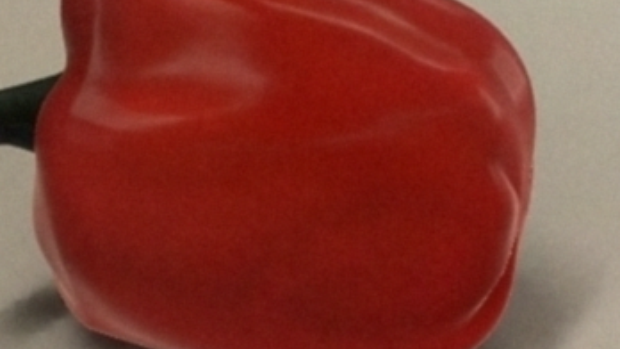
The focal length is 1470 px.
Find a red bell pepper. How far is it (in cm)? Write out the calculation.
Location: (335, 202)
Edges: (34, 80), (521, 236)
Size in pixels = √((521 - 34)² + (236 - 80)²) = 511 px
Physical size ≈ 8.0 cm
Distance from the camera = focal length × physical size / size in pixels = 1470 × 8.0 / 511 = 23.0 cm
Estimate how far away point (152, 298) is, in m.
0.22
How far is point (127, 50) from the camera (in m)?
0.22
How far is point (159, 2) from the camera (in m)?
0.22
